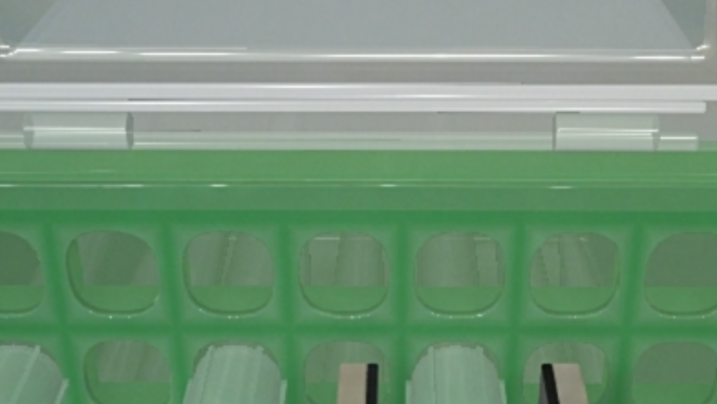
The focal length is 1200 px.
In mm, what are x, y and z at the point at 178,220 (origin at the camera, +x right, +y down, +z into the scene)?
(-25, 3, 168)

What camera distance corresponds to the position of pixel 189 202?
0.167 meters

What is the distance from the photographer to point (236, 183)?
166 mm

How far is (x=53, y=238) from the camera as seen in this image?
170 millimetres

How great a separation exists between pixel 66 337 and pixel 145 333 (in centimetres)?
1.2

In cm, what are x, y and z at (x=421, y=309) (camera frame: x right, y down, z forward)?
(0.9, 1.6, 17.4)

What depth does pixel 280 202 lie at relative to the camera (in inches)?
6.54

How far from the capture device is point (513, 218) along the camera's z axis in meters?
0.166

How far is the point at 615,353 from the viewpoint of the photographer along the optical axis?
17.6 cm

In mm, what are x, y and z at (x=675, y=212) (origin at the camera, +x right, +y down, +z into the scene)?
(44, 2, 165)

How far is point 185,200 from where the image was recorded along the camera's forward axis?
16.7 centimetres

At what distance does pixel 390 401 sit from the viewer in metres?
0.182

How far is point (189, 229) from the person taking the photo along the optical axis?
169 mm
